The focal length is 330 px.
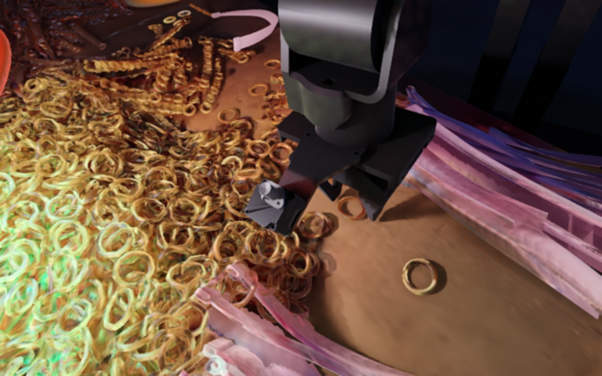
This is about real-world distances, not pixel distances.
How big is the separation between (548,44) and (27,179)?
30.72 inches

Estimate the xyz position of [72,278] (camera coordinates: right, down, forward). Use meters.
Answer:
(-0.174, 0.069, 0.250)

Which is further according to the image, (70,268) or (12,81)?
(12,81)

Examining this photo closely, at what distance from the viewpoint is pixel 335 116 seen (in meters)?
0.197

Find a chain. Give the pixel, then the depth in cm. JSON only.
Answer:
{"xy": [165, 49], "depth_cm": 51.6}

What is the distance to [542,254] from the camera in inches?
9.65

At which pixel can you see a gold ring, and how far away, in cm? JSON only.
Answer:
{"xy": [352, 218], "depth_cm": 30.9}

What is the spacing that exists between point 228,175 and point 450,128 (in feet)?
0.810

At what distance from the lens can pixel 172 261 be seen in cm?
26.6

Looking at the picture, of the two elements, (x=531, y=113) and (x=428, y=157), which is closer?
(x=428, y=157)

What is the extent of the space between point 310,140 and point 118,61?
0.371 meters

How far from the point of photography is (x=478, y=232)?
10.73 inches

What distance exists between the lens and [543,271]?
0.809ft

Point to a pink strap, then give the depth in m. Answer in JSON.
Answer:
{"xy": [350, 360], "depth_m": 0.218}

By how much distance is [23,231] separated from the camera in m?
0.268

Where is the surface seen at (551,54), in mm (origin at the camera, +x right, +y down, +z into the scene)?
(445, -237, 582)

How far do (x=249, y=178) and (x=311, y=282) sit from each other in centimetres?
12.5

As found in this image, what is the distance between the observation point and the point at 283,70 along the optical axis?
0.680 ft

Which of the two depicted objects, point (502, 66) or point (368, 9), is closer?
point (368, 9)

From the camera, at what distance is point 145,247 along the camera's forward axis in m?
0.254
